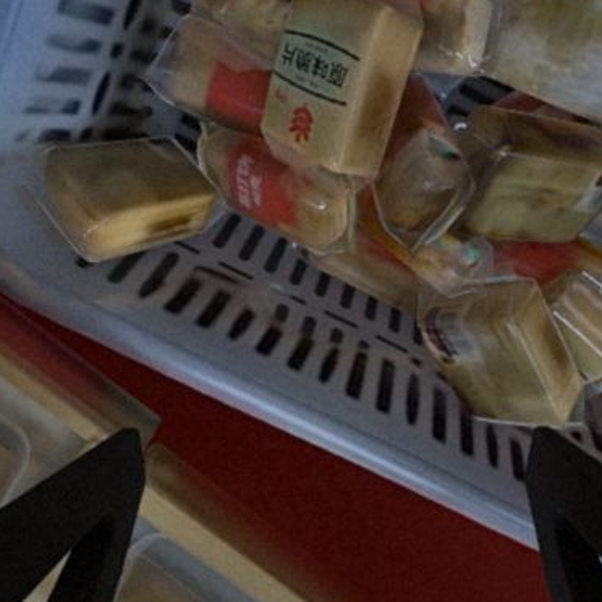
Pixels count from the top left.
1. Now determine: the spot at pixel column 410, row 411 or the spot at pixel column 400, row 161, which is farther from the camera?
It would be the spot at pixel column 410, row 411.
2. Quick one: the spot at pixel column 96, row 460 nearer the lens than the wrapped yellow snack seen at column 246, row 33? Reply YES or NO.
YES
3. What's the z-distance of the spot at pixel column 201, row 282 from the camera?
It's about 26.8 centimetres away.
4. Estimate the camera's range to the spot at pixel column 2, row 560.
Roughly 7.3 centimetres.
